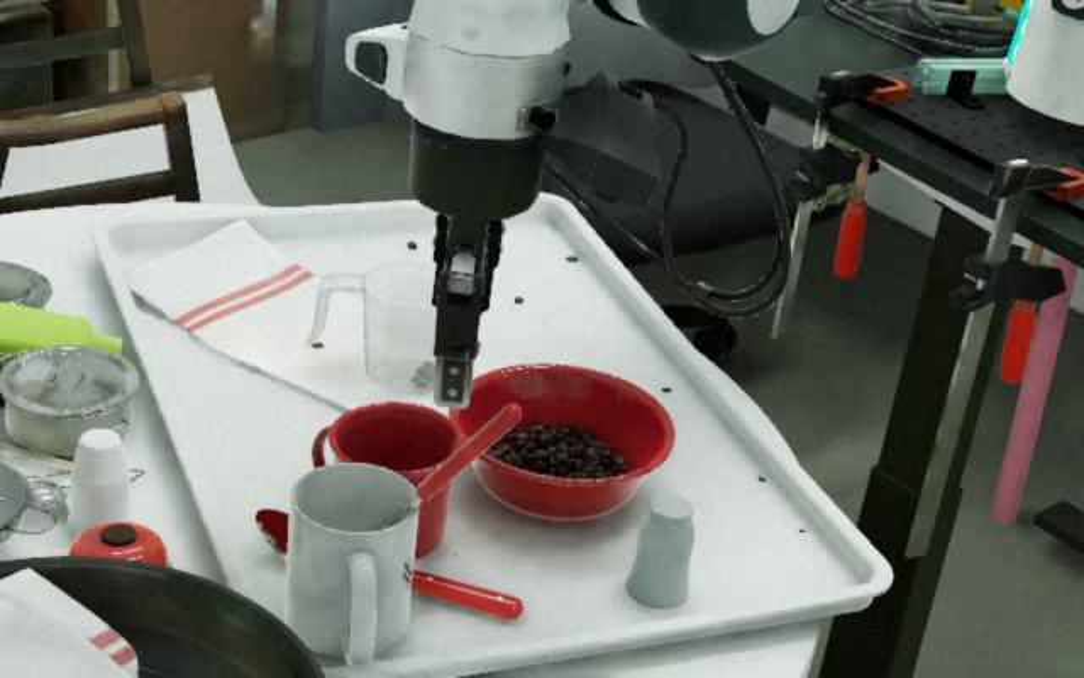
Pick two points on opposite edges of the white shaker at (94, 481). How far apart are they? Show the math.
Actual span ≈ 3.9 cm
Endpoints: (71, 482), (130, 480)
Apparent span = √((130 - 71)² + (482 - 480)²) = 59 px
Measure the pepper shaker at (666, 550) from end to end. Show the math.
Actual span ≈ 7.8 cm
Endpoints: (652, 608), (681, 496)
Apparent span = √((681 - 652)² + (608 - 496)²) = 116 px
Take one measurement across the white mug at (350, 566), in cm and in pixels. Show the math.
Actual span ≈ 12.5 cm
Endpoints: (345, 657), (357, 462)
Apparent span = √((357 - 345)² + (657 - 462)²) = 195 px
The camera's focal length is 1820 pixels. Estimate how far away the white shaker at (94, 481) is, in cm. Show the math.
Distance = focal length × actual span / apparent span = 1820 × 3.9 / 59 = 120.3 cm
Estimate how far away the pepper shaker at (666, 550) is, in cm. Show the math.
Distance = focal length × actual span / apparent span = 1820 × 7.8 / 116 = 122.4 cm
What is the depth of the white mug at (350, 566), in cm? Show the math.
Distance = focal length × actual span / apparent span = 1820 × 12.5 / 195 = 116.7 cm
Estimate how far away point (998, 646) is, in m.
2.46
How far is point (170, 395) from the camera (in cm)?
135.5
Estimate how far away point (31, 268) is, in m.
1.57
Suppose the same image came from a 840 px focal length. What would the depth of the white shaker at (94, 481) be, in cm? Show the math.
Distance = focal length × actual span / apparent span = 840 × 3.9 / 59 = 55.5 cm
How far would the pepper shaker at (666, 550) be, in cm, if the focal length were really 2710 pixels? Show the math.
Distance = focal length × actual span / apparent span = 2710 × 7.8 / 116 = 182.2 cm
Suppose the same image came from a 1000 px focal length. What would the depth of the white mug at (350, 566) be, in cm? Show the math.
Distance = focal length × actual span / apparent span = 1000 × 12.5 / 195 = 64.1 cm
